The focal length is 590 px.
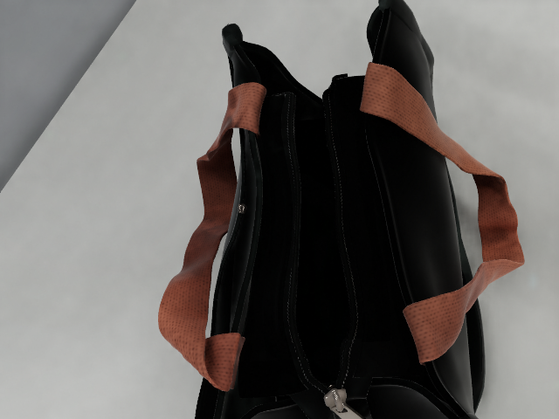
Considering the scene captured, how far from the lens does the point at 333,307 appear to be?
0.444 metres

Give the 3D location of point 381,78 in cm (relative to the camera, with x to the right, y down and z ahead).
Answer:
(5.0, -6.4, 28.8)

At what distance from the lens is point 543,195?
0.437m

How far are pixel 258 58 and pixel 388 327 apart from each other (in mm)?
153

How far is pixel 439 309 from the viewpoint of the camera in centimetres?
26.1

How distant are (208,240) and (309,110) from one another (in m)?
0.097

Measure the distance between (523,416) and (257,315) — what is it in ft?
0.771

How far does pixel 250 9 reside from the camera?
0.529 metres

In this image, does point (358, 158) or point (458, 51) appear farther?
point (458, 51)

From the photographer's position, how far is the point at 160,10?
1.802 feet

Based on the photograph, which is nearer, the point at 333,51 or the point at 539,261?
the point at 539,261

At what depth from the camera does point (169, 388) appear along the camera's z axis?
45.9cm

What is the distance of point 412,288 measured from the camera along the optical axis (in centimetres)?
26.8

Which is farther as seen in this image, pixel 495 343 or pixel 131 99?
pixel 131 99

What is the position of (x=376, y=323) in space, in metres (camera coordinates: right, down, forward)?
(0.044, 0.052, 0.266)

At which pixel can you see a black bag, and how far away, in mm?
[389, 278], 275 mm

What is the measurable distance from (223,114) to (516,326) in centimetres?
28.9

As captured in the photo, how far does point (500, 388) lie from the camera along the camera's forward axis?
1.347 ft
